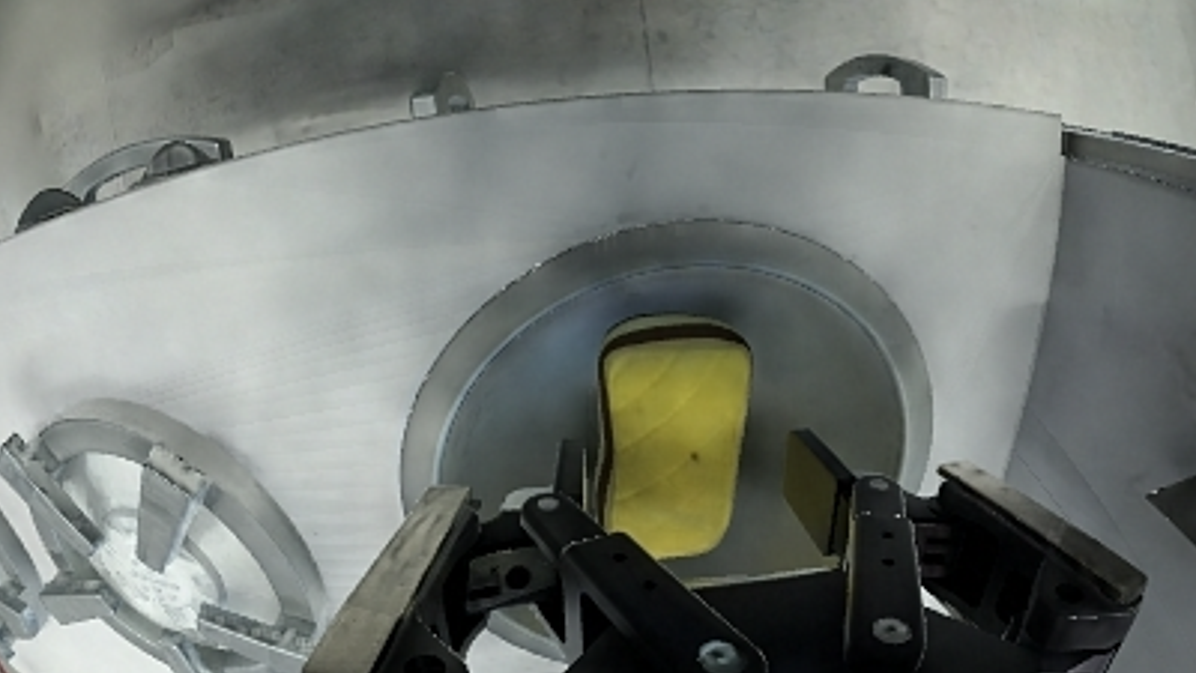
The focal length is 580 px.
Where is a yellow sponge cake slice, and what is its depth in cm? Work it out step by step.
Pixel: (659, 456)
Edges: (598, 434), (740, 438)
Apparent size = √((740 - 598)² + (438 - 434)²) = 142 px
Real size ≈ 4.7 cm
Depth = focal length × real size / apparent size = 580 × 4.7 / 142 = 19.2 cm
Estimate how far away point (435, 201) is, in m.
0.127
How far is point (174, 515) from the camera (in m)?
0.127
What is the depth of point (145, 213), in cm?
12.0
